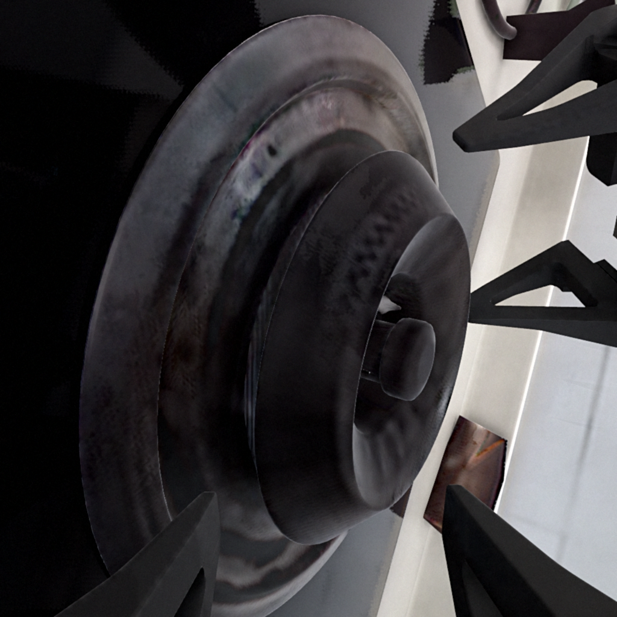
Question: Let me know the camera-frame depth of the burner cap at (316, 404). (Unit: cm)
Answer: Somewhere near 12.7 cm.

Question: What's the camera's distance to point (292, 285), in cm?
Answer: The camera is 12.3 cm from point (292, 285).

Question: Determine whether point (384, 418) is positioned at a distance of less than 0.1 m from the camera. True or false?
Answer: false

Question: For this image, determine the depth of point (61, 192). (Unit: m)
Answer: 0.092 m, roughly.

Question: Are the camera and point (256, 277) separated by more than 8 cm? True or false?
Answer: true

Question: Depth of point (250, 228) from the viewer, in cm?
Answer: It's about 13.3 cm away.

